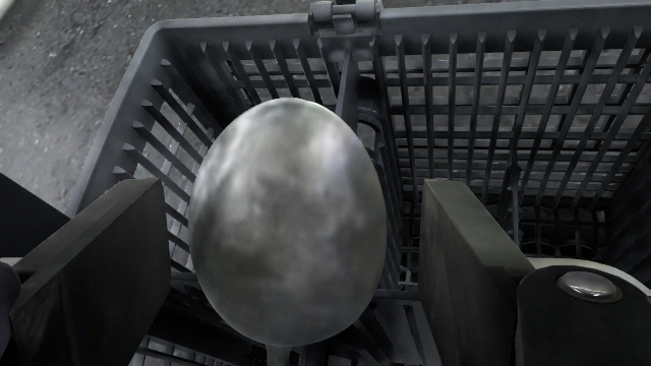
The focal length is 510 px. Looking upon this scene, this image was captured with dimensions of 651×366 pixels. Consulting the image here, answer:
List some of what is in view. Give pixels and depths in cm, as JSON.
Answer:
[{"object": "metal spoon", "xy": [280, 273], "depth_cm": 8.7}]

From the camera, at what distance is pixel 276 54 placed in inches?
5.81

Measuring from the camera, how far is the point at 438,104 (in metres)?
0.17

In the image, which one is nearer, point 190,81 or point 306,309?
point 306,309

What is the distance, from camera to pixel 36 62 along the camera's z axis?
0.33 m

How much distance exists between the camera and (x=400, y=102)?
0.17 meters

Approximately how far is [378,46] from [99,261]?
0.329 feet

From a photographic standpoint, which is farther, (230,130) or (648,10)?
(648,10)

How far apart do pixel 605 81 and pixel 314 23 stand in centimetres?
8.1

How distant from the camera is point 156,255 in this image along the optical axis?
87 millimetres

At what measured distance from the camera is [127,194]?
80mm

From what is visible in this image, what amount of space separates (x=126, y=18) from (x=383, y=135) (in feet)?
0.80

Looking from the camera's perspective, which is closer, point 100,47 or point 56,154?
point 56,154

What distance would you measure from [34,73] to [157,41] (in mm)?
230

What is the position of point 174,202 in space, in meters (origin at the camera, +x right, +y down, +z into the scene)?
(-0.078, 0.010, 0.265)

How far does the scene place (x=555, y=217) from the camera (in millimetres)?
212

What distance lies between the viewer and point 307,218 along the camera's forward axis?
0.277ft

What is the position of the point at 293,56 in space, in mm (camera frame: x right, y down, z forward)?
(-9, -37, 151)
